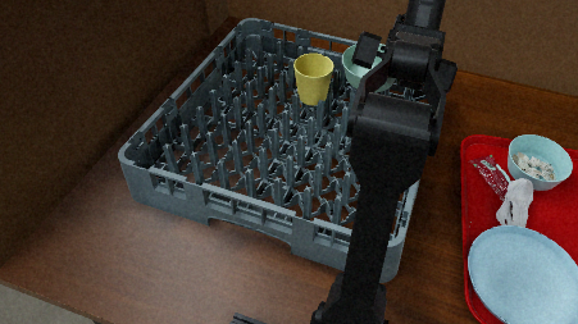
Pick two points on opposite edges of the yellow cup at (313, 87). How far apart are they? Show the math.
Physical size ≈ 10.4 cm
Endpoints: (313, 54), (313, 105)
Apparent size = 105 - 54 = 51 px
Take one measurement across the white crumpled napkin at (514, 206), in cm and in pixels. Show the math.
Physical size ≈ 9.0 cm
Endpoints: (509, 225), (522, 178)
Apparent size = √((522 - 509)² + (225 - 178)²) = 49 px
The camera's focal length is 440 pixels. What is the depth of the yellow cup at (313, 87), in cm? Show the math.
Distance = focal length · physical size / apparent size = 440 · 10.4 / 51 = 89.7 cm
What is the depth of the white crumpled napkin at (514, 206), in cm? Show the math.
Distance = focal length · physical size / apparent size = 440 · 9.0 / 49 = 80.8 cm
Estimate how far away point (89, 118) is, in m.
0.803
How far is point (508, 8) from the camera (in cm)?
100.5
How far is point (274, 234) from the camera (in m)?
0.716
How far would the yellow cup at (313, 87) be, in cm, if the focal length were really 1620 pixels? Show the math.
Distance = focal length · physical size / apparent size = 1620 · 10.4 / 51 = 330.4 cm
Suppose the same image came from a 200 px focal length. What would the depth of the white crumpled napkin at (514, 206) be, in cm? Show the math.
Distance = focal length · physical size / apparent size = 200 · 9.0 / 49 = 36.7 cm
